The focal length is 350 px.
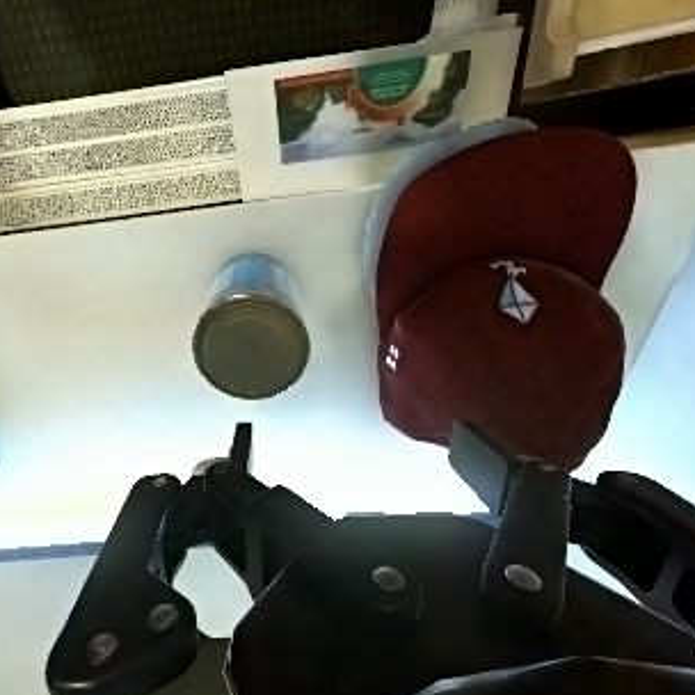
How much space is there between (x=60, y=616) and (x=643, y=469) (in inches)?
25.30

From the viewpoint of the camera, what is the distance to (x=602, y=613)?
0.072 metres

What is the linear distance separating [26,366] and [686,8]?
25.81 inches

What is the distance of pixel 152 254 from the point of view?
271 mm

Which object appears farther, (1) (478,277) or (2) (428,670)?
(1) (478,277)

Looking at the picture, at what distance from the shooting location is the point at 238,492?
87 millimetres

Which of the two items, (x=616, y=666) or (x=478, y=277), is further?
(x=478, y=277)

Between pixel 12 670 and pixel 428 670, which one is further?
pixel 12 670

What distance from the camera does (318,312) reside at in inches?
13.14

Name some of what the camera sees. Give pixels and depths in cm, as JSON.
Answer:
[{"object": "blue can", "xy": [254, 300], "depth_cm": 19.8}, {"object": "maroon cap", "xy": [510, 346], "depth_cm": 26.9}, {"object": "pale blue cap", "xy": [453, 140], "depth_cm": 27.8}]

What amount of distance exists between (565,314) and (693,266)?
0.194 metres

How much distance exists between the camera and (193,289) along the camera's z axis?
0.293 meters

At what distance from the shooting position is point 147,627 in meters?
0.048

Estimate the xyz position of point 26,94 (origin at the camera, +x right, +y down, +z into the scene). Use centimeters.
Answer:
(-79.6, -60.4, 73.4)

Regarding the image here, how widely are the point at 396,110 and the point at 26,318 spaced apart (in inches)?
17.41

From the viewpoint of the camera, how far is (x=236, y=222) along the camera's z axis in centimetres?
28.1

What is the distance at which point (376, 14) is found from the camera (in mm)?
903

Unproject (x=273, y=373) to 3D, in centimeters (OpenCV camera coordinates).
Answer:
(-5.8, 2.0, 22.3)
